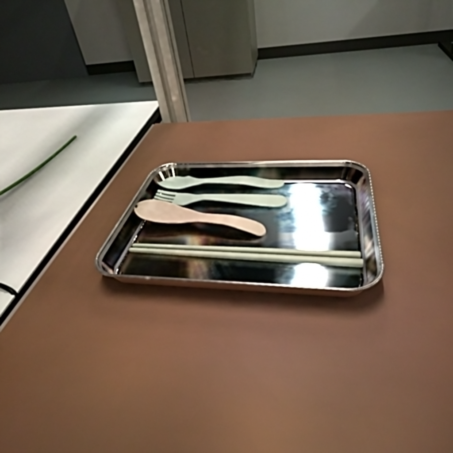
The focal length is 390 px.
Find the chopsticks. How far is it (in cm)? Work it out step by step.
Location: (351, 263)
Edge pixels: (130, 247), (363, 263)
Size in pixels = √((363 − 130)² + (263 − 247)²) = 234 px
True size ≈ 22.2 cm
Distance from the camera = focal length × true size / size in pixels = 390 × 22.2 / 234 = 37.0 cm
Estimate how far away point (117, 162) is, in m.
0.573
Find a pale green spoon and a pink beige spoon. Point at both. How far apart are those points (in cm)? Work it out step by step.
Pale green spoon: at (186, 183), depth ≈ 48.2 cm
Pink beige spoon: at (152, 214), depth ≈ 43.2 cm
Offset across the image ≈ 5.2 cm
Depth offset = 48.2 − 43.2 = 5.0 cm
Total distance = √(offset across the image² + depth offset²) = √(5.2² + 5.0²) = 7.2 cm
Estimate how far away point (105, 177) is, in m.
0.542
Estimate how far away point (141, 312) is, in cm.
33.8
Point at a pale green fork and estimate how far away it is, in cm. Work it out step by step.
Location: (179, 197)
Edge pixels: (154, 197), (286, 202)
Size in pixels = √((286 − 154)² + (202 − 197)²) = 132 px
True size ≈ 15.3 cm
Distance from the camera = focal length × true size / size in pixels = 390 × 15.3 / 132 = 45.2 cm
